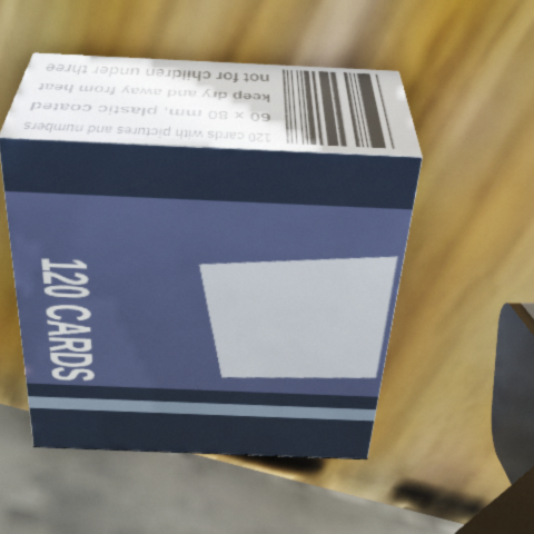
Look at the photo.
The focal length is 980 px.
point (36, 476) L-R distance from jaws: Left by 48mm
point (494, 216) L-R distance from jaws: Right by 67mm
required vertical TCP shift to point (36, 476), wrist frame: Down by 75mm
